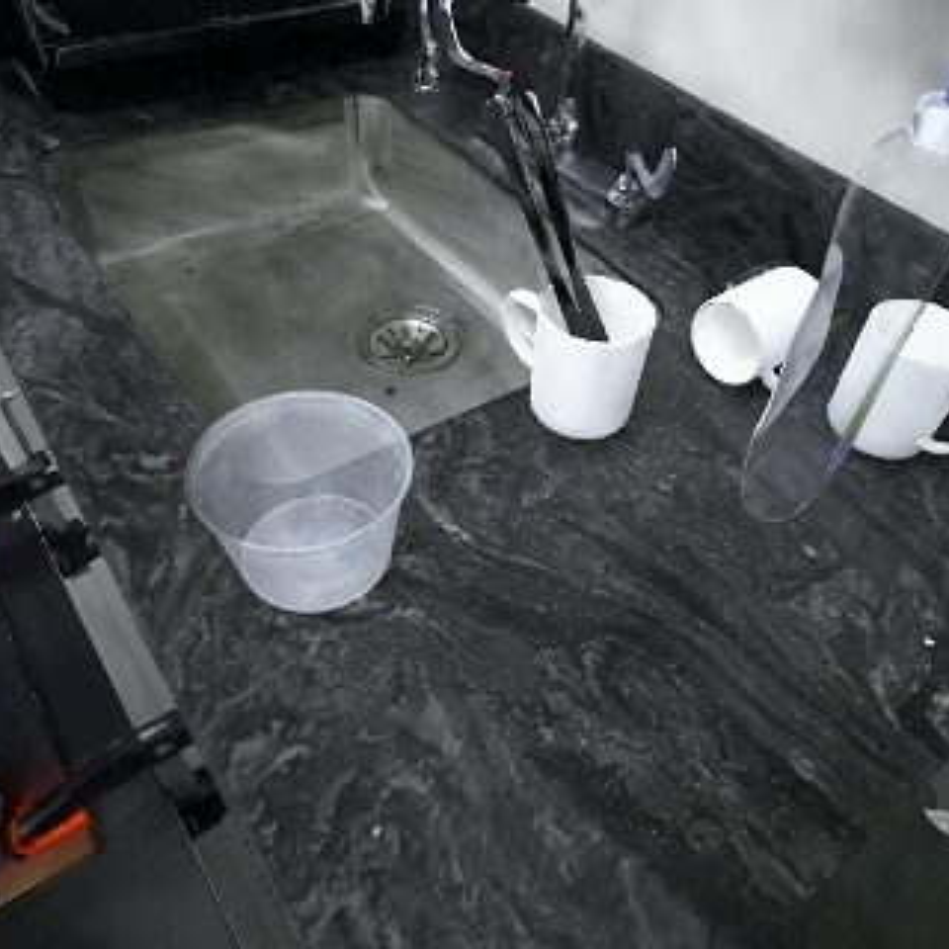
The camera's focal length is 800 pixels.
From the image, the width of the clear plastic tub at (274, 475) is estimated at 115 millimetres.
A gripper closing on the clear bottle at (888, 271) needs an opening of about 58 millimetres.
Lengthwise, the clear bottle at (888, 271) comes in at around 234 millimetres.
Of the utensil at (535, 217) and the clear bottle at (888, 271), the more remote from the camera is the utensil.
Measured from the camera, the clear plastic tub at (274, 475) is 488 millimetres away.
